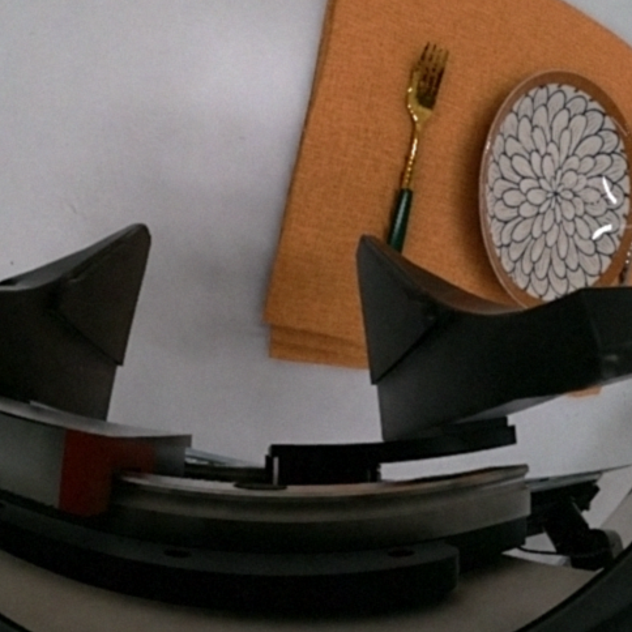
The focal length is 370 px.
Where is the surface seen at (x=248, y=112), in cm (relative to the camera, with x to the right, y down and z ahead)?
(-4.6, -14.4, 23.6)

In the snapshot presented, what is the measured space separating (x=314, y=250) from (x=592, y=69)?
1.079 ft

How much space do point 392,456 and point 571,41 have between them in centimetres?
38.7

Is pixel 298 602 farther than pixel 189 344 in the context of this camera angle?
No

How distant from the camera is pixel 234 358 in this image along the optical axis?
31.1cm

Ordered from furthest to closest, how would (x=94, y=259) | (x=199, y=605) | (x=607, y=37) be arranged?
1. (x=607, y=37)
2. (x=94, y=259)
3. (x=199, y=605)

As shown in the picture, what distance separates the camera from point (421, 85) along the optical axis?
0.229 metres

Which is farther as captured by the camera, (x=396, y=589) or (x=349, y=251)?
(x=349, y=251)

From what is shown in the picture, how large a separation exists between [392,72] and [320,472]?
25.2 cm

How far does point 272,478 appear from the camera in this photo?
9.9 cm

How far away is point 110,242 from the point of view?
10.7 cm

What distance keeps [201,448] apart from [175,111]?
31.2 cm

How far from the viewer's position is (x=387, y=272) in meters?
0.113

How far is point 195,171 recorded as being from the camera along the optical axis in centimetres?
24.8

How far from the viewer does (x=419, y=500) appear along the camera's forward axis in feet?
0.117

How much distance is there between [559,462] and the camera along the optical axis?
0.440m

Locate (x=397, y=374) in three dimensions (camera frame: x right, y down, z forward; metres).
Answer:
(0.025, 0.018, 0.113)
